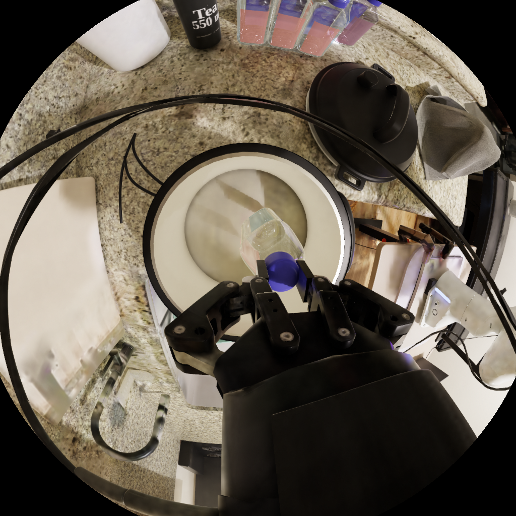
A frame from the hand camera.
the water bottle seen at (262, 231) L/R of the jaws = left
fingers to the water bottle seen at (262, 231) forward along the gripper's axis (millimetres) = 31
